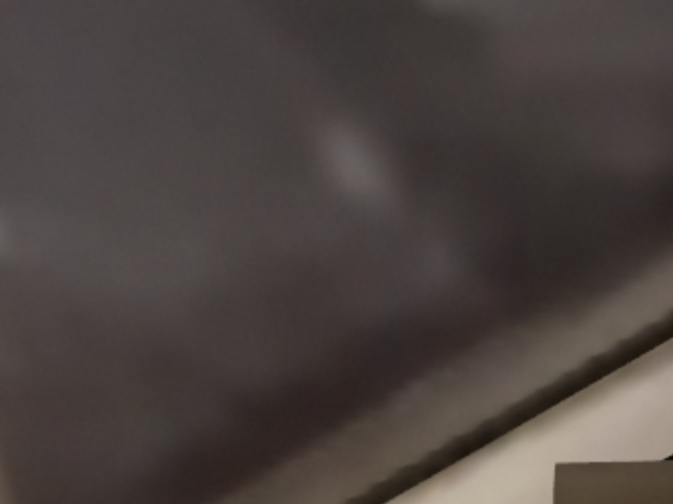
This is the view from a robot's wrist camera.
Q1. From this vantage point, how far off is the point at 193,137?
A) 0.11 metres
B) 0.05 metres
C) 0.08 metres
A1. A) 0.11 metres

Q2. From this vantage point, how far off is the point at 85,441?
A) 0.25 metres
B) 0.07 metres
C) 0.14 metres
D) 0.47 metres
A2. C) 0.14 metres

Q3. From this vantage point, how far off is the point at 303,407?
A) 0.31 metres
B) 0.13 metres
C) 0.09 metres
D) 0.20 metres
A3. B) 0.13 metres

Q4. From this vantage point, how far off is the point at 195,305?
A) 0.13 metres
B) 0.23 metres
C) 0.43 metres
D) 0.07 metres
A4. A) 0.13 metres

